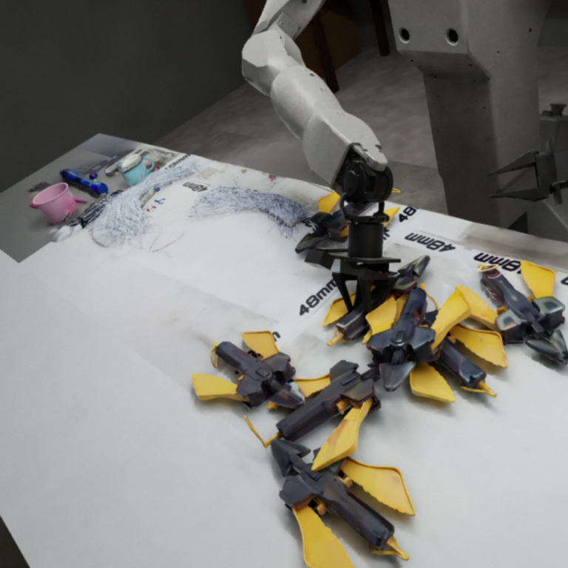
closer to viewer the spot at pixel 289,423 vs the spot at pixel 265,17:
The spot at pixel 289,423.
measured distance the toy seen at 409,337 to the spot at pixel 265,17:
761 millimeters.
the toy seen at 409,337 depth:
800 millimeters.
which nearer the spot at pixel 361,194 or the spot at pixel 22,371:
The spot at pixel 361,194.
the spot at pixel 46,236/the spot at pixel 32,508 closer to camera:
The spot at pixel 32,508.
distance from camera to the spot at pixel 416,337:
794 millimeters.
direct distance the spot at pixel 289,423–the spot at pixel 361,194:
363 millimeters.
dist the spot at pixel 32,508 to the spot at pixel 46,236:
928 millimeters.
